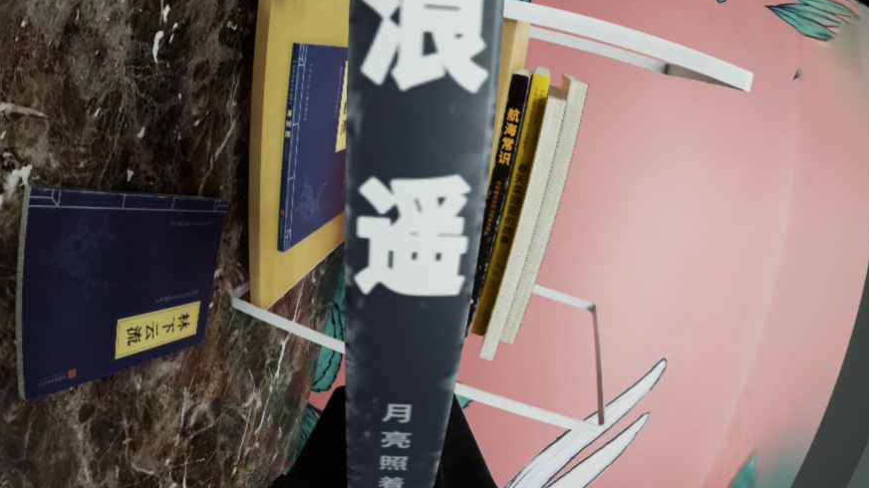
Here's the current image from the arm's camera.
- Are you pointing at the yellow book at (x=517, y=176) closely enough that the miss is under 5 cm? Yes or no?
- No
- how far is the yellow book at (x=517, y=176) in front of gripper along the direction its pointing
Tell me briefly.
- 20.8 cm ahead.
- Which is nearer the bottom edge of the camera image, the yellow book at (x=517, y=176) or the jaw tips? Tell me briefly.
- The jaw tips are closer to the bottom edge than the yellow book at (x=517, y=176).
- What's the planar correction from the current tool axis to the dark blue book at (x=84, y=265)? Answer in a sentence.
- It's 18.4 cm left and 4.8 cm down in the gripper's frame.
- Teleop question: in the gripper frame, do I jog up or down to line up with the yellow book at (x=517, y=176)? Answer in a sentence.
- In gripper coordinates, the vertical direction toward the yellow book at (x=517, y=176) is down.
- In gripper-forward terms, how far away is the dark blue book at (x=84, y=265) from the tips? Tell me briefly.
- About 10.9 cm.
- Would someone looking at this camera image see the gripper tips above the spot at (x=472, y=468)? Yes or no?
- Yes.
